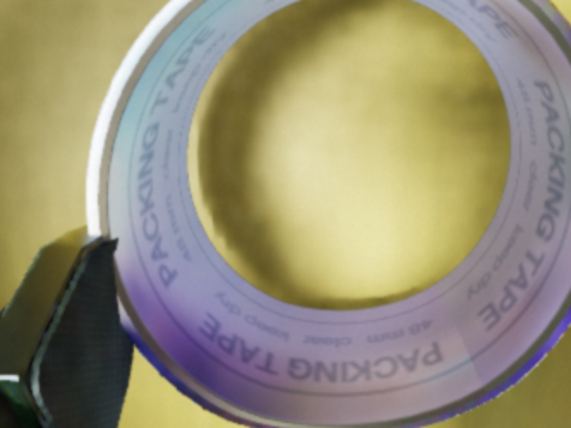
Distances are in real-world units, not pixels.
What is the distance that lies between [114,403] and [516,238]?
0.279 feet

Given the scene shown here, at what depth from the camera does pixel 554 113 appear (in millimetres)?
98

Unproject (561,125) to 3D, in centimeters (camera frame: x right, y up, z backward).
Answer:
(4.9, 1.5, -9.6)

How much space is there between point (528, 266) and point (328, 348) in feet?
0.149

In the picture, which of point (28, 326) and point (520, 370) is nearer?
point (28, 326)

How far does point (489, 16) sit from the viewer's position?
98mm

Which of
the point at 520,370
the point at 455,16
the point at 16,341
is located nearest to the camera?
the point at 16,341

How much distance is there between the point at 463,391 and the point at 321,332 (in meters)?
0.043

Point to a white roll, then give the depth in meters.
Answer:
(535, 269), 0.103 meters

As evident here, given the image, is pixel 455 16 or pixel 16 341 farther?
pixel 455 16

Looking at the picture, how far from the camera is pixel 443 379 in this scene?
0.101 m

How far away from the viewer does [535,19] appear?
7.9 centimetres

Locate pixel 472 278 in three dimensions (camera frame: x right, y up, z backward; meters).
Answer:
(0.042, -0.015, -0.128)

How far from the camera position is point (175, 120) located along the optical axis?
0.121m

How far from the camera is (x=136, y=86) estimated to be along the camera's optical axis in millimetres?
85

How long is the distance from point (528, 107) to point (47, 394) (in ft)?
0.333

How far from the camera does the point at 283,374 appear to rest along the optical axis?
0.365 ft

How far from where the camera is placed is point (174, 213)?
12.5 centimetres
